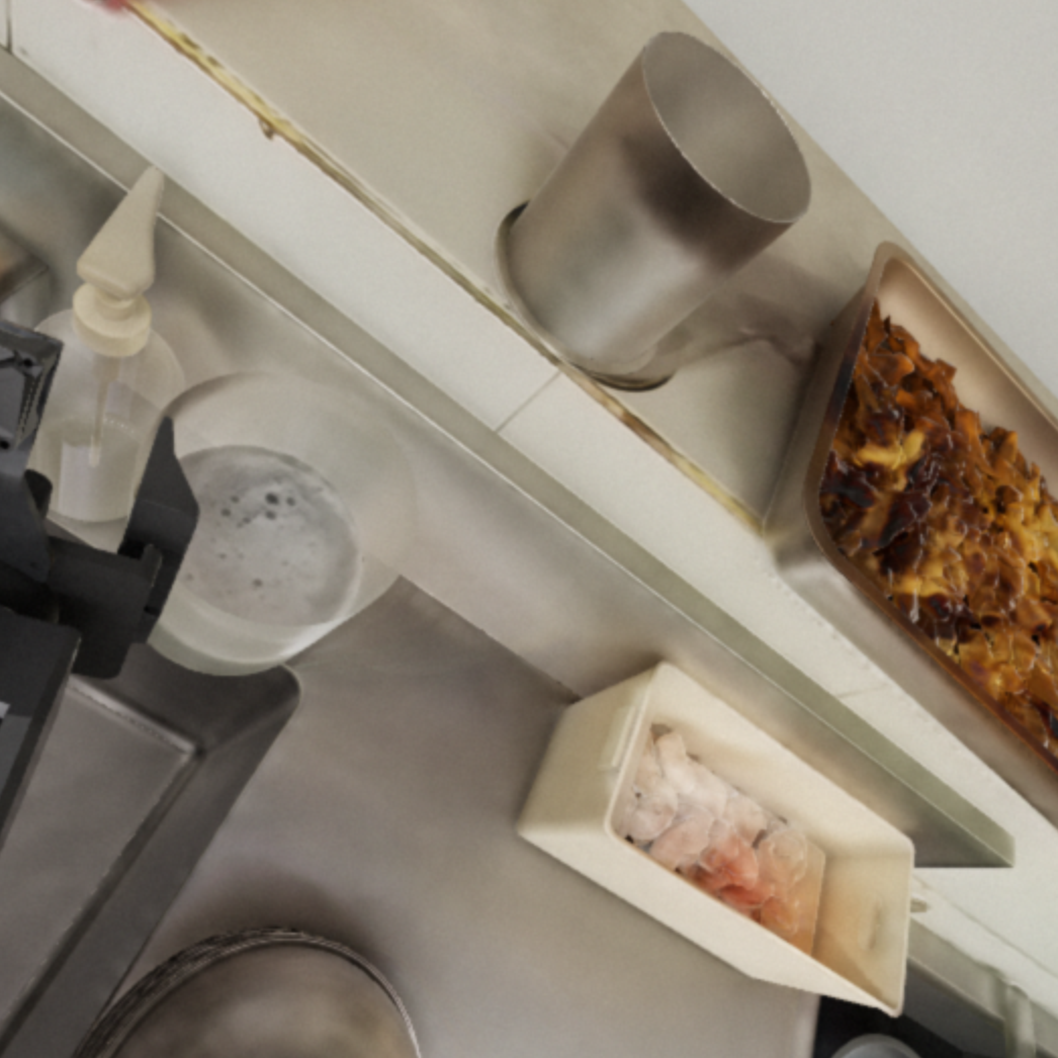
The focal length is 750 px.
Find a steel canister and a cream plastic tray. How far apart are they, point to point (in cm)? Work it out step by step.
Steel canister: at (620, 225), depth ≈ 32.0 cm
Cream plastic tray: at (583, 775), depth ≈ 49.3 cm
Offset in the image plane ≈ 29.2 cm
Depth offset = 49.3 − 32.0 = 17.3 cm
Straight-line distance = √(offset in the image plane² + depth offset²) = √(29.2² + 17.3²) = 33.9 cm
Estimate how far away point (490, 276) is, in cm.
37.5
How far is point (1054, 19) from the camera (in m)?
0.532
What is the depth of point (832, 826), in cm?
58.8
